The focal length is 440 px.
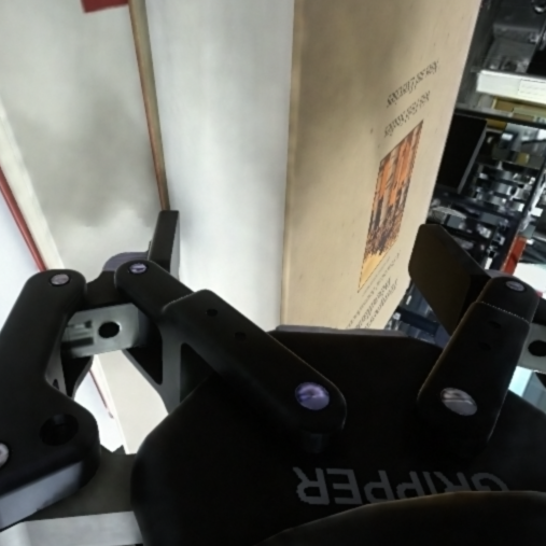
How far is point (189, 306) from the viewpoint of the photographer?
0.305 feet

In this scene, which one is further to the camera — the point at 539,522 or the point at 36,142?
the point at 36,142

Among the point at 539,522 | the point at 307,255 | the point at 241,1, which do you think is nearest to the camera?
the point at 539,522

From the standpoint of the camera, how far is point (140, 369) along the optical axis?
4.51 inches

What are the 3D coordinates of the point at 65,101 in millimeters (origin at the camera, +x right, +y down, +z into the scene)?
(-55, -45, 107)

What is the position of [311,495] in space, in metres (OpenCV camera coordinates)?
(0.005, 0.033, 0.070)

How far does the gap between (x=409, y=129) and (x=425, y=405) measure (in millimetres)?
143

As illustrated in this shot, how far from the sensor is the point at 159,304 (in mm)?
99

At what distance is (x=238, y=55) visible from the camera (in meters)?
0.11

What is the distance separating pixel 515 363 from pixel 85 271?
117 mm

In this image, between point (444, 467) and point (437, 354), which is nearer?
point (444, 467)

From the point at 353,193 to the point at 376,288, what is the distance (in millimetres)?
102

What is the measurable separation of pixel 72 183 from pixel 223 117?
48 millimetres

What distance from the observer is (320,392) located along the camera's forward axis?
0.254 feet

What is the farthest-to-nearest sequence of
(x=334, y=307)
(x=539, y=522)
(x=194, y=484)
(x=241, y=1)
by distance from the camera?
(x=334, y=307) → (x=241, y=1) → (x=194, y=484) → (x=539, y=522)

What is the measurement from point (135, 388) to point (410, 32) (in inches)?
6.83

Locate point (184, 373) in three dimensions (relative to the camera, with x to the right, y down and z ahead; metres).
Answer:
(-0.020, 0.022, 0.099)

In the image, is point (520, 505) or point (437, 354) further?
point (437, 354)

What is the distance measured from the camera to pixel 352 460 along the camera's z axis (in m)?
0.08

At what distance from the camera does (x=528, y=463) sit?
80 mm

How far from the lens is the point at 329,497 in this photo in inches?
2.77

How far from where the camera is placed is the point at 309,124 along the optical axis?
10.7cm
